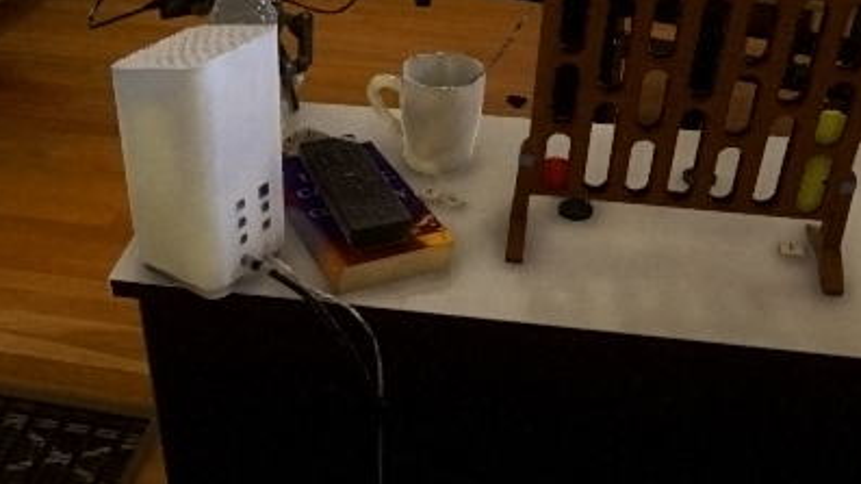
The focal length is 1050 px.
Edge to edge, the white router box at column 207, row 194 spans 12.7 cm.
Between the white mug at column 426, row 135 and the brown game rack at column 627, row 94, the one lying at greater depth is the white mug.
